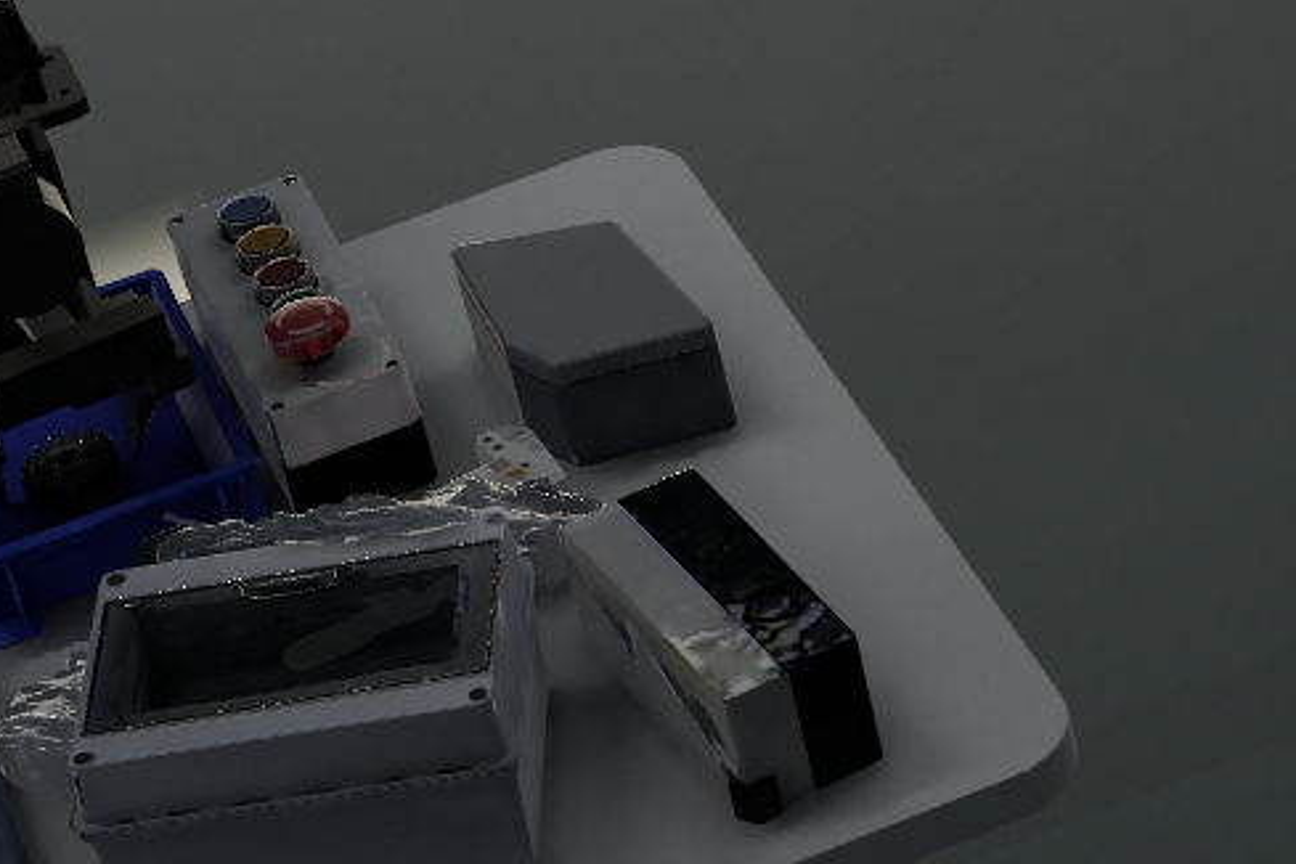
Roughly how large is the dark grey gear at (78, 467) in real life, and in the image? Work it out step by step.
True span ≈ 4.8 cm
Edges: (23, 487), (117, 455)
Span in pixels = sqrt((117 - 23)^2 + (487 - 455)^2) = 99 px
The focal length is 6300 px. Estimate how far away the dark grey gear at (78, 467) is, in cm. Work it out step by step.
Distance from the camera = focal length * true span / span in pixels = 6300 * 4.8 / 99 = 305.5 cm
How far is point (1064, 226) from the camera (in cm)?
437.0
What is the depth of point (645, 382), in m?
2.960
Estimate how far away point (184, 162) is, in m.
4.721
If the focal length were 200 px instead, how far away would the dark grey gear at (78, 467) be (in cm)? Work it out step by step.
Distance from the camera = focal length * true span / span in pixels = 200 * 4.8 / 99 = 9.7 cm
